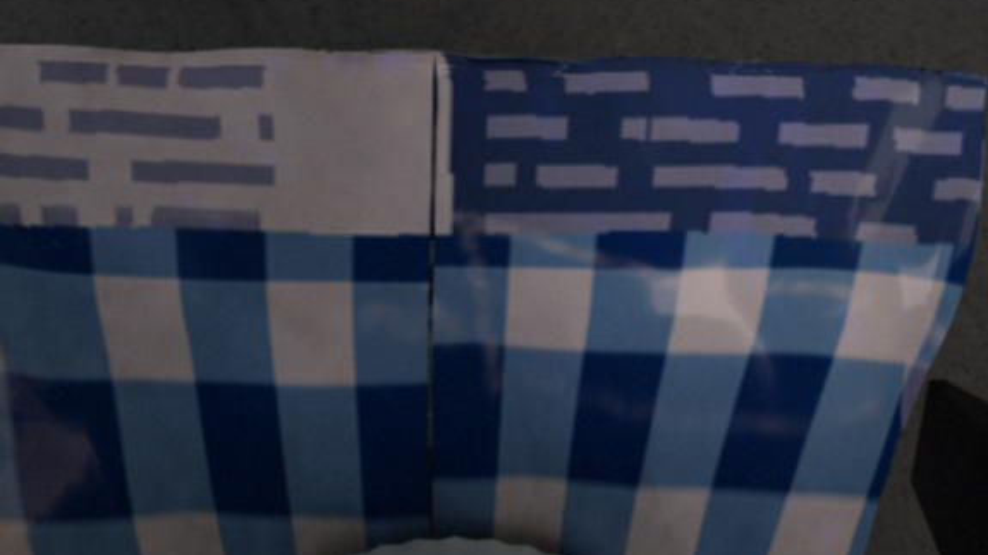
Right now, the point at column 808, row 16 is 25 cm from the gripper tips.
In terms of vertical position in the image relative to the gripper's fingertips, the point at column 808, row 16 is further up.
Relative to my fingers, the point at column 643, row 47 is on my right.
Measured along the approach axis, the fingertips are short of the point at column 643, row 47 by 23 cm.
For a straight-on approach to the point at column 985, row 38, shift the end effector 15 cm right and 1 cm up.
